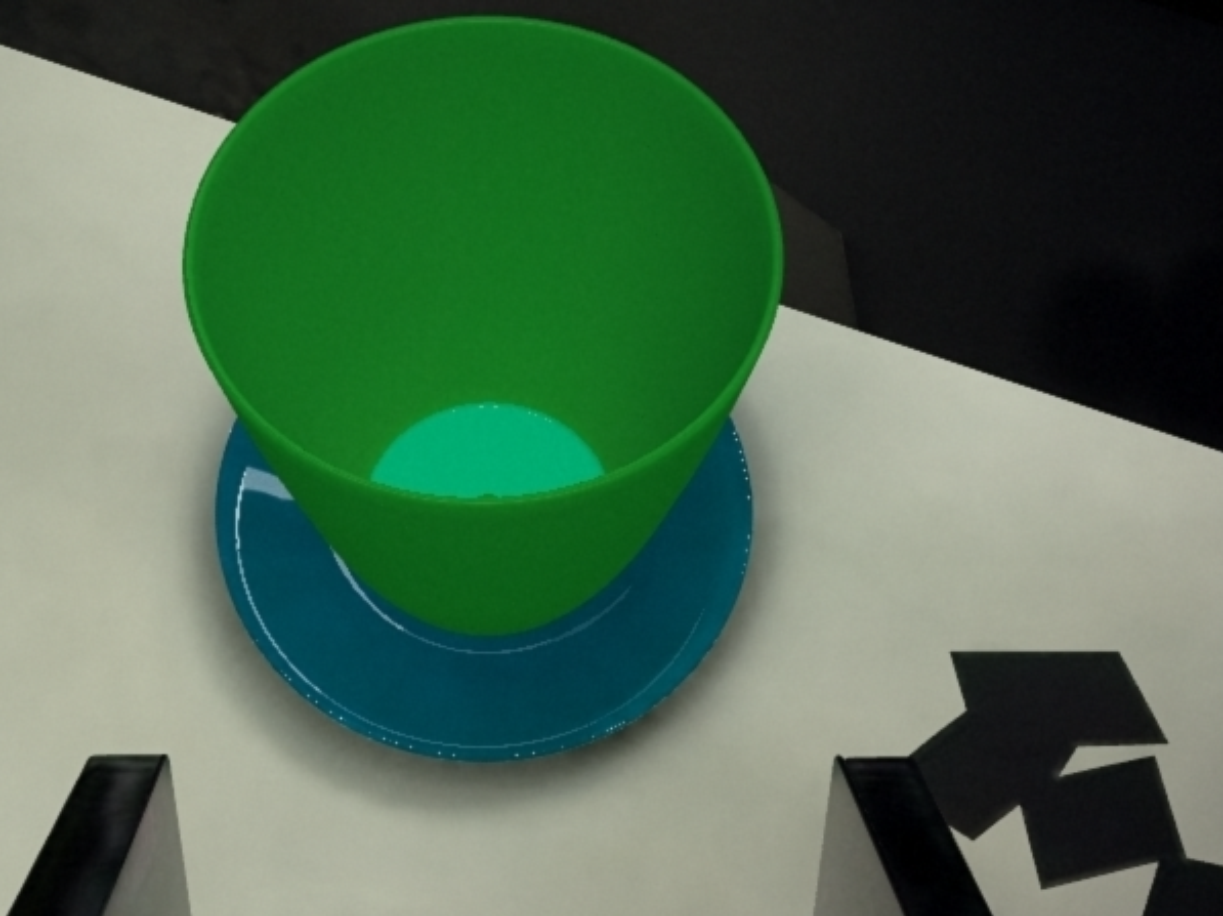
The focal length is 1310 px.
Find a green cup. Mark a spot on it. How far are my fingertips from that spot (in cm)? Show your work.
Where the fingertips would meet: pixel (501, 812), depth ≈ 12.5 cm
Green cup: pixel (425, 195), depth ≈ 20.9 cm
Ahead = object depth − fingertip depth = 20.9 − 12.5 = 8.4 cm
Right of the fingertips ≈ -1.2 cm
Down from the fingertips ≈ -8.4 cm
Straight-line distance = √(ahead² + right² + down²) = √(8.4² + (-1.2)² + (-8.4)²) = 11.9 cm
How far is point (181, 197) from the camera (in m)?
0.28
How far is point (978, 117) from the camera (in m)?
1.25
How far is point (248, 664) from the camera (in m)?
0.24
